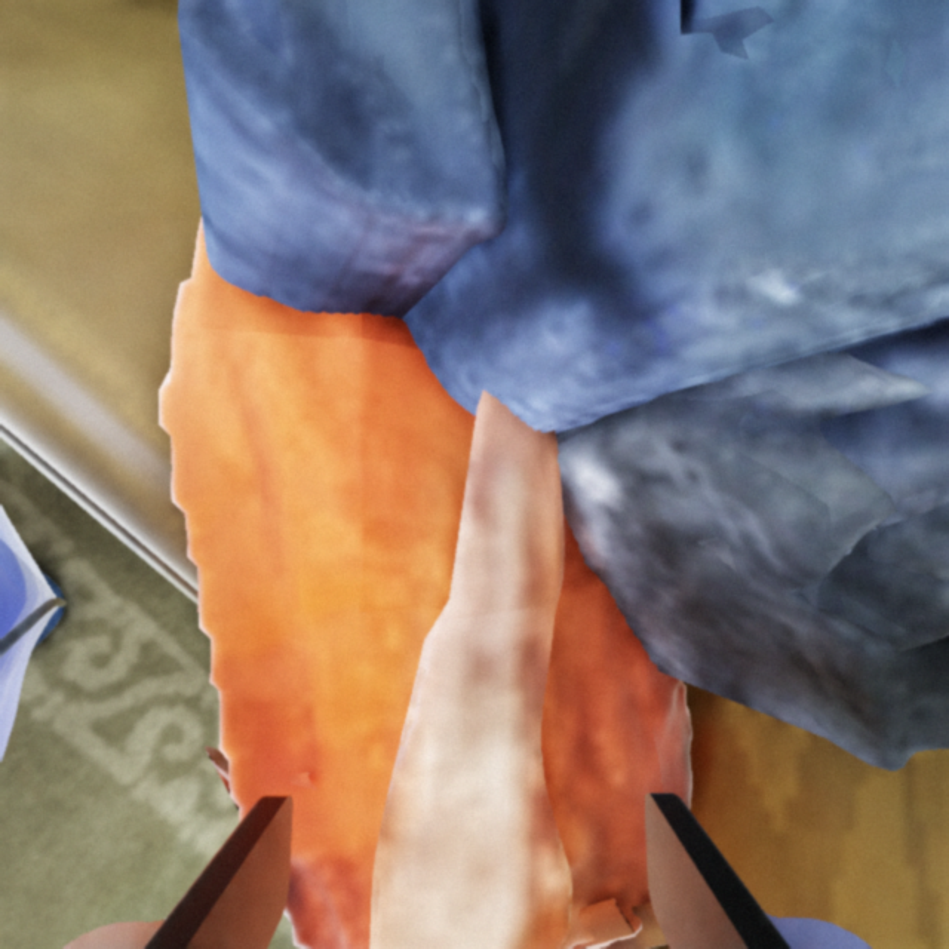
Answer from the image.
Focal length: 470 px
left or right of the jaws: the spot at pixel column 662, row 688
right
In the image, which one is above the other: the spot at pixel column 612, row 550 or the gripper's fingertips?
the spot at pixel column 612, row 550
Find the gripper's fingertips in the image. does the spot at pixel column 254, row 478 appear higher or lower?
higher
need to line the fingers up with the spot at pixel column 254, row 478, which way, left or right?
left
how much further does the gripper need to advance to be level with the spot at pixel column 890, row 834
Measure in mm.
71
